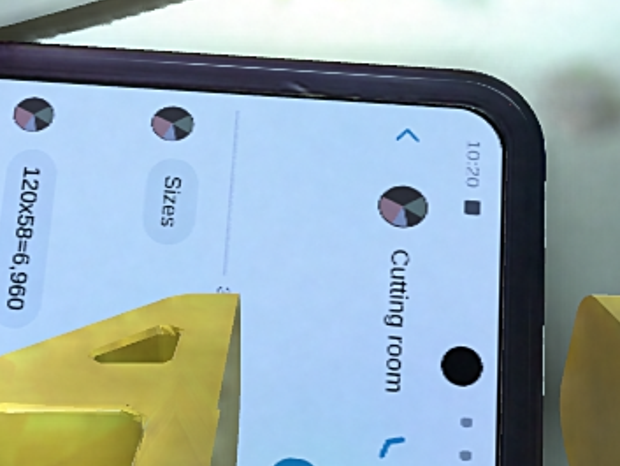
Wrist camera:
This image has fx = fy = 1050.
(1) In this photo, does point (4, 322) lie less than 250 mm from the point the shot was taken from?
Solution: Yes.
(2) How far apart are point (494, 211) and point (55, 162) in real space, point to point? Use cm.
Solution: Straight line: 5.9 cm.
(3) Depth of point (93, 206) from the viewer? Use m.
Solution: 0.138 m from the camera.
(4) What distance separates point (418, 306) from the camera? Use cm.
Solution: 13.7 cm from the camera.
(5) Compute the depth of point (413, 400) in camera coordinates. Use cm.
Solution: Roughly 13.6 cm from the viewpoint.
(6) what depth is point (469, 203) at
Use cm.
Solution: That's 13.9 cm.
